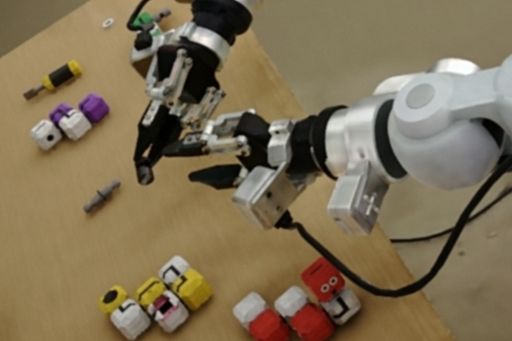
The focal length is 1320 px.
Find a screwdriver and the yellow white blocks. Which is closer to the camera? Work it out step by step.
Screwdriver: at (72, 65), depth ≈ 178.2 cm
Yellow white blocks: at (115, 307), depth ≈ 133.5 cm
Comparison: 133.5 < 178.2
Closer to the camera: yellow white blocks
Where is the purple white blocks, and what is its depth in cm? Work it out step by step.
Location: (46, 134)
Endpoints: (41, 147), (98, 95)
Span in the image = sqrt((98 - 41)^2 + (147 - 95)^2) = 77 px
Real span ≈ 10.0 cm
Distance = focal length * real span / span in the image = 1320 * 10.0 / 77 = 171.4 cm
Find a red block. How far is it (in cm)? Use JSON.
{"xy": [269, 336], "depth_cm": 120.1}
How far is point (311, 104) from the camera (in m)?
2.778
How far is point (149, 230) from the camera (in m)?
1.450
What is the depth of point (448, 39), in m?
2.723
